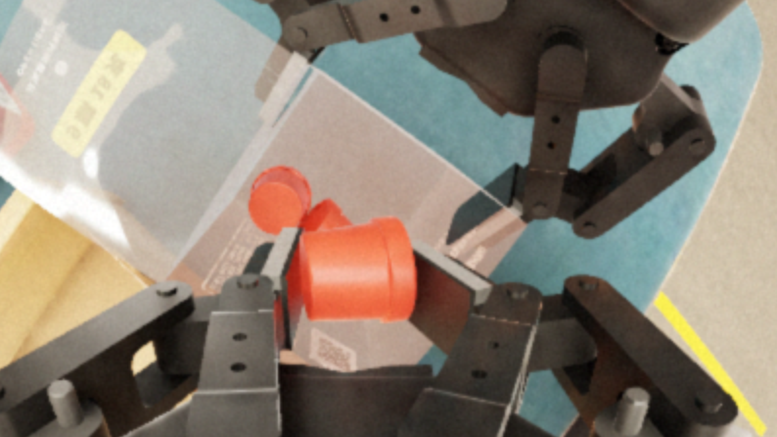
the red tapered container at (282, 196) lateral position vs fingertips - 3.3 centimeters left.
